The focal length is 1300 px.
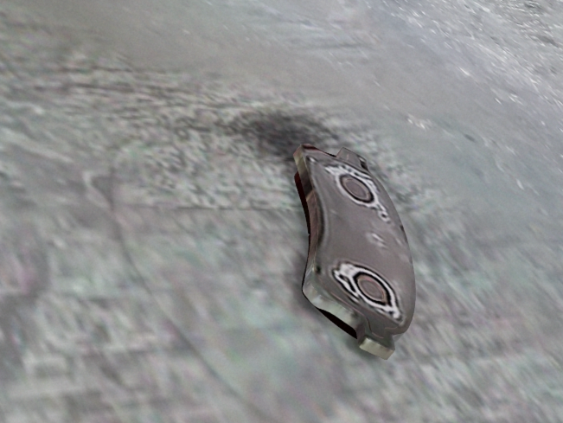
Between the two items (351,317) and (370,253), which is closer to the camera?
(351,317)

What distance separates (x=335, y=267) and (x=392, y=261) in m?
0.036

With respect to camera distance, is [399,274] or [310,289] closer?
[310,289]

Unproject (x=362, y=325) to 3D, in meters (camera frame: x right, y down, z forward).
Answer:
(0.029, 0.041, 0.469)

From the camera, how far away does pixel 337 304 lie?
0.469 metres

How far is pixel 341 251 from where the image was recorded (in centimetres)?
49.7

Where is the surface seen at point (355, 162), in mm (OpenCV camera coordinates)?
(32, -21, 561)

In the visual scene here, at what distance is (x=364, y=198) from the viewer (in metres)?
0.541

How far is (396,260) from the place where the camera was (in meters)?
0.515

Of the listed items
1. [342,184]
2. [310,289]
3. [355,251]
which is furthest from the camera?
[342,184]

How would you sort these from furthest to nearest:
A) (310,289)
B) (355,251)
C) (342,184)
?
(342,184), (355,251), (310,289)

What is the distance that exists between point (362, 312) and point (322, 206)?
59 millimetres

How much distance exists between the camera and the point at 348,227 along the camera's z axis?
513mm

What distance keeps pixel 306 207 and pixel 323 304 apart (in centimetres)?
6.7

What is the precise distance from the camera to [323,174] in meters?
0.535

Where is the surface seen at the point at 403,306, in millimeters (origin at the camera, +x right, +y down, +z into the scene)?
(46, 36, 492)

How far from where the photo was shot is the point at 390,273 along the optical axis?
505mm

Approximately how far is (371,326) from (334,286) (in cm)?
2.0

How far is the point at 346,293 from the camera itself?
18.73 inches

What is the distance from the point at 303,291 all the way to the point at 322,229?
0.038 metres

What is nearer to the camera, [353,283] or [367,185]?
[353,283]

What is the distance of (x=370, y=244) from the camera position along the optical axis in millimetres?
513

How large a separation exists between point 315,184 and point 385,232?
1.36 inches
